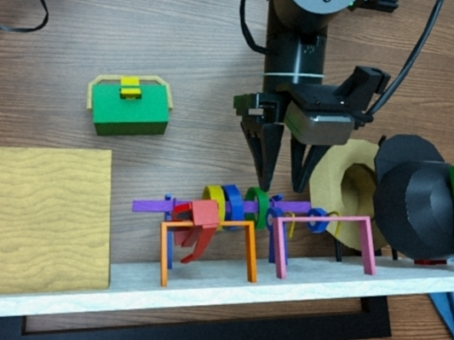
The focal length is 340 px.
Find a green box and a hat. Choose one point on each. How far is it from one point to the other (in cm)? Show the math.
Green box: pixel (126, 116), depth ≈ 48.9 cm
Hat: pixel (429, 208), depth ≈ 34.9 cm
Gap across the image ≈ 36.1 cm
Depth gap = 48.9 − 34.9 = 14.0 cm
Total distance = √(gap across the image² + depth gap²) = √(36.1² + 14.0²) = 38.7 cm
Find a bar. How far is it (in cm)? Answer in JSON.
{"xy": [152, 207], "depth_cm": 42.6}
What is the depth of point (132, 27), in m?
0.597
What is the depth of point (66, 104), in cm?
55.1
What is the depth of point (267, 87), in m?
0.325
